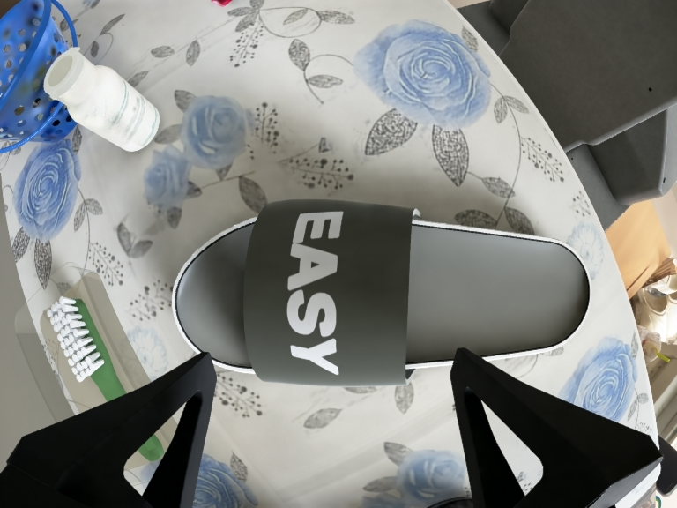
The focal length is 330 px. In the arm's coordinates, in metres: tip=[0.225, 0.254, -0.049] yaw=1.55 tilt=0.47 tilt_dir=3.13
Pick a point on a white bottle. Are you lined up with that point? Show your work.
White bottle: at (115, 118)
Spot straight below the gripper: (333, 349)
Offset right in the picture ~ -0.148 m
Offset up in the picture ~ 0.134 m
Picture right, in the arm's axes = (cos(yaw), sin(yaw)) = (cos(1.55), sin(1.55)) = (0.021, 1.000)
Picture up, in the arm's axes = (-sin(yaw), cos(yaw)) = (-1.000, 0.021)
Move = offset right * picture right + offset up * picture up = -0.148 * (0.021, 1.000) + 0.134 * (-1.000, 0.021) = (-0.137, -0.145) m
New position = tip + move = (0.225, 0.254) + (-0.137, -0.145) = (0.088, 0.109) m
Length of the move = sqrt((-0.137)**2 + (-0.145)**2) = 0.199 m
Lined up (within 0.02 m)? 0.199 >= 0.02, so no
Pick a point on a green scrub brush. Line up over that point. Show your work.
Green scrub brush: at (70, 319)
Spot straight below the gripper: (333, 349)
Offset right in the picture ~ -0.204 m
Offset up in the picture ~ -0.006 m (as if seen from straight overhead; perspective puts the point's pixel above the landing spot)
Picture right, in the arm's axes = (cos(yaw), sin(yaw)) = (cos(1.55), sin(1.55)) = (0.021, 1.000)
Picture up, in the arm's axes = (-sin(yaw), cos(yaw)) = (-1.000, 0.021)
Move = offset right * picture right + offset up * picture up = -0.204 * (0.021, 1.000) + (-0.006) * (-1.000, 0.021) = (0.002, -0.204) m
New position = tip + move = (0.225, 0.254) + (0.002, -0.204) = (0.227, 0.050) m
Length of the move = sqrt(0.002**2 + (-0.204)**2) = 0.204 m
Lined up before moving (within 0.02 m)? 0.204 >= 0.02, so no
